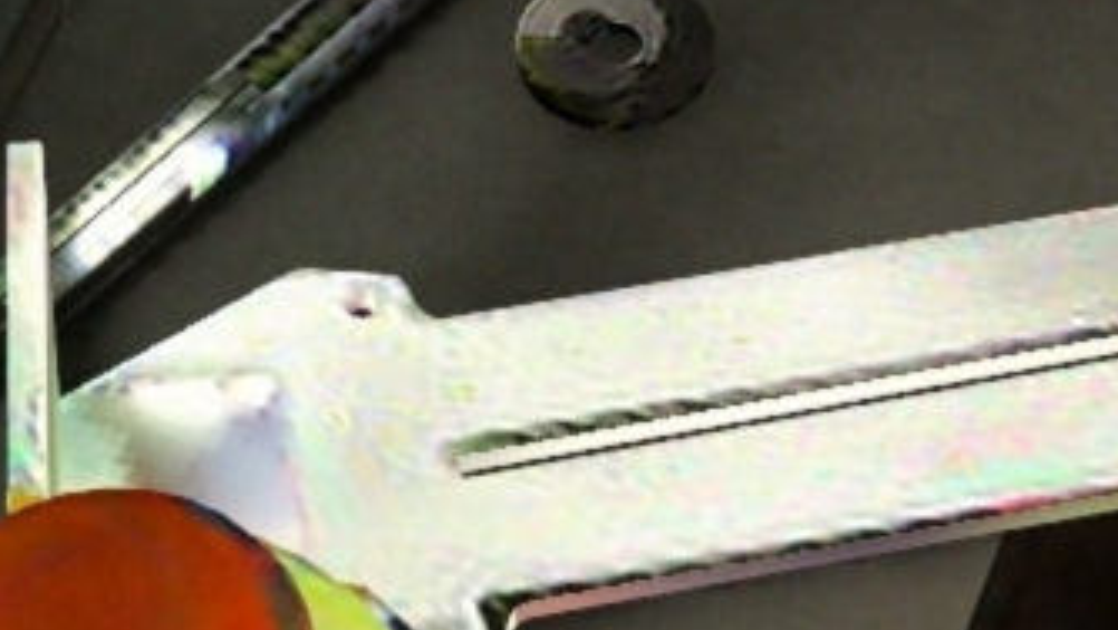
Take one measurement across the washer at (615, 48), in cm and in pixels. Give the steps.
True size ≈ 2.5 cm
Edge pixels: (516, 48), (716, 48)
Apparent size = 716 - 516 = 200 px
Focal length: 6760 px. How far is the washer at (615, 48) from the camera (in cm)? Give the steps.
Depth = focal length × true size / apparent size = 6760 × 2.5 / 200 = 84.5 cm
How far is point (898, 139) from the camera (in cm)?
83.5
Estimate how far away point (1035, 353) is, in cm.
80.7
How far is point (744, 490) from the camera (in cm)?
79.4
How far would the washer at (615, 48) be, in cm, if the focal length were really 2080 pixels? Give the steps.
Depth = focal length × true size / apparent size = 2080 × 2.5 / 200 = 26.0 cm
